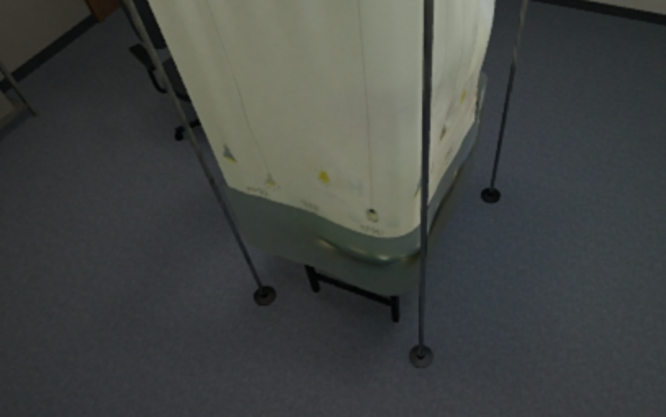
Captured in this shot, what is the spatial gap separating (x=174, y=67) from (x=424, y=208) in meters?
2.366

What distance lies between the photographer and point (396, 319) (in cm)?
257.9

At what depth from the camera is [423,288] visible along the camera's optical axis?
196.3 cm

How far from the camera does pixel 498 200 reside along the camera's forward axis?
3030 mm

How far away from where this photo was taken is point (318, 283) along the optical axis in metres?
2.756

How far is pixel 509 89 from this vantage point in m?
2.469

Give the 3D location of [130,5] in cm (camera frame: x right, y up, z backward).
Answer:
(-56.1, 56.3, -158.4)

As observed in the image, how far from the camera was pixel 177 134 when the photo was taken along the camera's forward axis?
367.6 centimetres

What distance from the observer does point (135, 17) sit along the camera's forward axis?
5.280 ft

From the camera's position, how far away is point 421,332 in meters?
2.250

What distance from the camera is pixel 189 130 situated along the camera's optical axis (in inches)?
75.98

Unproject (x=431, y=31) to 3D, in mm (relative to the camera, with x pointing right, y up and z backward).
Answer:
(216, 384, -1150)

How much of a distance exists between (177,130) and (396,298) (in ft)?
6.666

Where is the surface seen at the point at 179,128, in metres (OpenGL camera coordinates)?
(-1.008, 0.522, -3.648)
